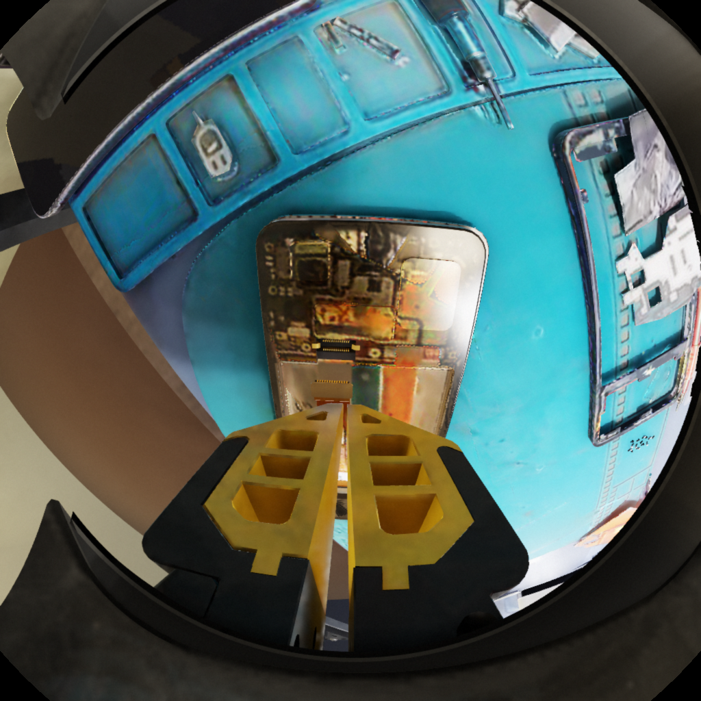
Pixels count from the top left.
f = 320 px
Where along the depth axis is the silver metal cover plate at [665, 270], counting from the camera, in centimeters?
8.4
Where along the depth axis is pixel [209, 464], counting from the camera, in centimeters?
5.7
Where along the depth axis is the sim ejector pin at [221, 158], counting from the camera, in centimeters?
8.1
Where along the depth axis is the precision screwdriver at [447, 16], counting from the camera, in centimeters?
5.0
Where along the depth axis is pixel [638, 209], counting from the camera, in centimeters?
7.5
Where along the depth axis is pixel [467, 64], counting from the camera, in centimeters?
6.4
